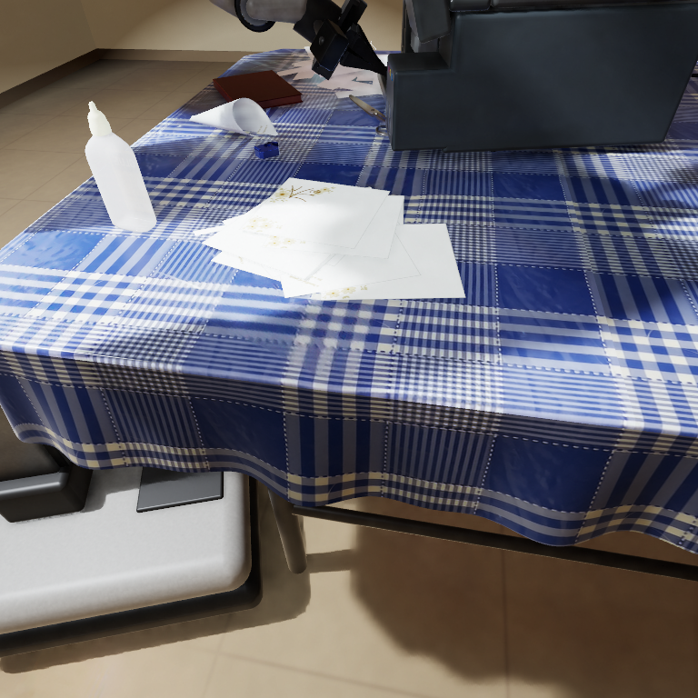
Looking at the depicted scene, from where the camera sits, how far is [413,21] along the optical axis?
0.510m

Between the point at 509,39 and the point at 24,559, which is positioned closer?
the point at 509,39

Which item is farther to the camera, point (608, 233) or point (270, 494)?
point (270, 494)

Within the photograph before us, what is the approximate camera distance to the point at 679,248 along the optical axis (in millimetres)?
447

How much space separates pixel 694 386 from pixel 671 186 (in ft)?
1.019

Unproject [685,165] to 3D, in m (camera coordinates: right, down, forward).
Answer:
(0.390, -0.212, 0.570)

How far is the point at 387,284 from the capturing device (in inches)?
16.43

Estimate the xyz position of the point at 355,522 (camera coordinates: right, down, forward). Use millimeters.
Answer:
(11, 278, 789)

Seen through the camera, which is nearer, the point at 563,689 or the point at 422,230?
the point at 422,230

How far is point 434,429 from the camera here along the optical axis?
34.5cm

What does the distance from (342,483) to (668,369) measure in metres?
0.251

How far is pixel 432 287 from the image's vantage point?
0.413 m

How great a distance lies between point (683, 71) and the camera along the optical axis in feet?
1.759

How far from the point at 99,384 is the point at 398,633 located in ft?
2.472

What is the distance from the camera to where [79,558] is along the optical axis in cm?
80.1

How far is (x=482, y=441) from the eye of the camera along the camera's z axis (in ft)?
1.126

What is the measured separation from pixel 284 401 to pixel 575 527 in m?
0.235
